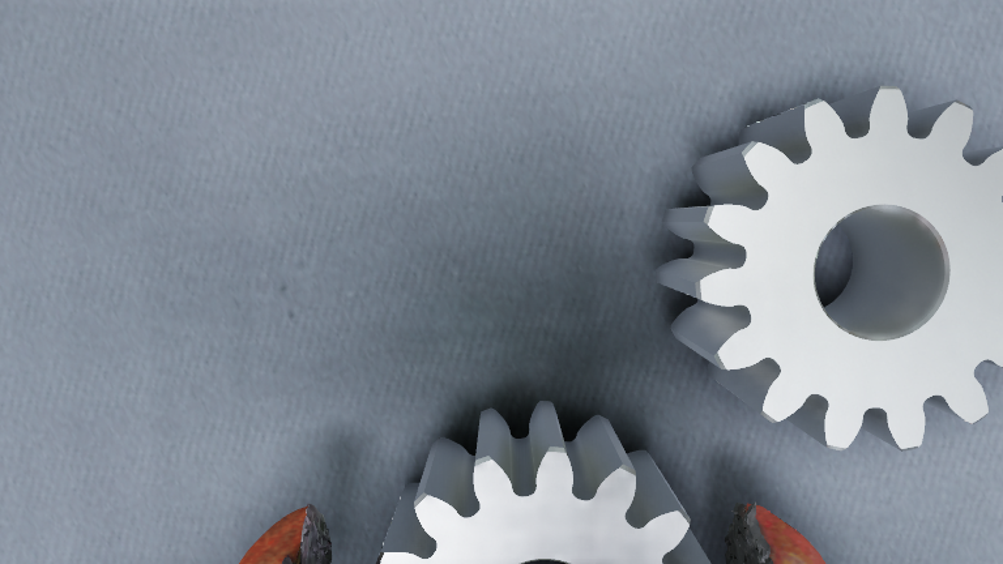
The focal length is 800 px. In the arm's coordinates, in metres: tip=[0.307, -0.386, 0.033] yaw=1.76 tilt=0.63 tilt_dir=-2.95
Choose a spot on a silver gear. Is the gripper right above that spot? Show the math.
Silver gear: pixel (908, 280)
Where the gripper would land: (531, 500)
Offset right in the image ≈ 0.046 m
Offset up in the image ≈ 0.034 m
Image right, in the arm's axes = (cos(yaw), sin(yaw)) = (cos(1.76), sin(1.76)) = (-0.188, 0.982)
Image up, in the arm's axes = (-sin(yaw), cos(yaw)) = (-0.982, -0.188)
Move = offset right × image right + offset up × image up = 0.046 × (-0.188, 0.982) + 0.034 × (-0.982, -0.188) = (-0.042, 0.039) m
Goal = tip + move = (0.307, -0.386) + (-0.042, 0.039) = (0.265, -0.347) m
Distance to move = √((-0.042)² + 0.039²) = 0.057 m
Lined up (within 0.02 m)? 0.057 ≥ 0.02, so no
